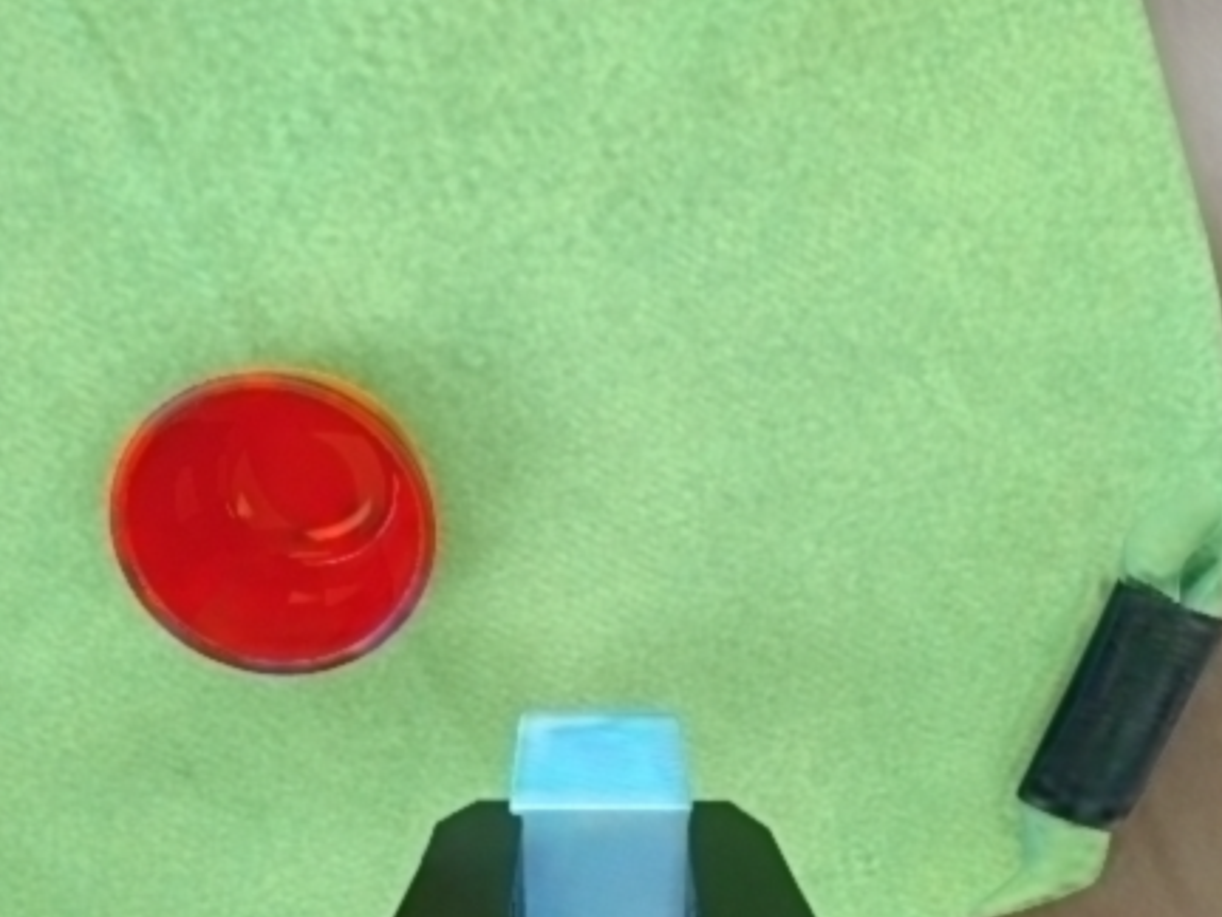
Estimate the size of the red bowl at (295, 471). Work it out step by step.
Physical size ≈ 4.7 cm
Opposite edges: (110, 522), (435, 522)
Size in pixels = 435 − 110 = 325 px
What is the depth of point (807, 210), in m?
0.17
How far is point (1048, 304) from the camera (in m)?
0.17
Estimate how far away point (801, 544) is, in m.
0.19
